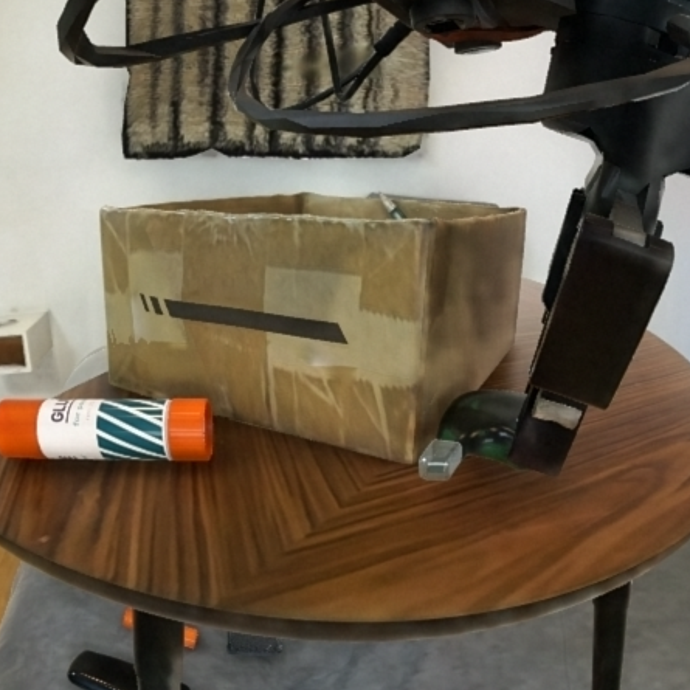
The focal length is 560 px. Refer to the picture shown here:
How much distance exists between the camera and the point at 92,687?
549 millimetres

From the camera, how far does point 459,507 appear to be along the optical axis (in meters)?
0.213

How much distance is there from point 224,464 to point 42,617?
0.690m

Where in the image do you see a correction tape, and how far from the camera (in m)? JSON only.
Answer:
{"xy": [464, 428], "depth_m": 0.219}

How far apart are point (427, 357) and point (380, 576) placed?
9.6 centimetres

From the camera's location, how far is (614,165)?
0.503 feet

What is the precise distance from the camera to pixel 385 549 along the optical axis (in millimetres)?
187

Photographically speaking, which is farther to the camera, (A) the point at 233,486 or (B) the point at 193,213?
(B) the point at 193,213

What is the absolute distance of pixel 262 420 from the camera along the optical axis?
276mm

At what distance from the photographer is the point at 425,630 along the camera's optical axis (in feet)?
0.512

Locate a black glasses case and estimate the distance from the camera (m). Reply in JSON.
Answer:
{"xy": [109, 684], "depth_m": 0.554}

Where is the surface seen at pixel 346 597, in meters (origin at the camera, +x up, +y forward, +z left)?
(-0.078, 0.163, 0.001)

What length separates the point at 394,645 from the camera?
0.699 metres

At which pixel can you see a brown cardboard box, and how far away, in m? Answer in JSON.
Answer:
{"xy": [369, 323], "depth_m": 0.234}

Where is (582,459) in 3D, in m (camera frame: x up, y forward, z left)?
(-0.055, 0.250, -0.114)

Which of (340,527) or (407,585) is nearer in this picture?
(407,585)

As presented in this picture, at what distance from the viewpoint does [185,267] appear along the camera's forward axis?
0.266m

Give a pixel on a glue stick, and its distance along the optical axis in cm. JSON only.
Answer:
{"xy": [189, 436], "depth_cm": 23.0}

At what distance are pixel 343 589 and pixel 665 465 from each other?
17.7 cm

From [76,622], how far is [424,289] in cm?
74.5

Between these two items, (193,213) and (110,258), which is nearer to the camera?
(193,213)
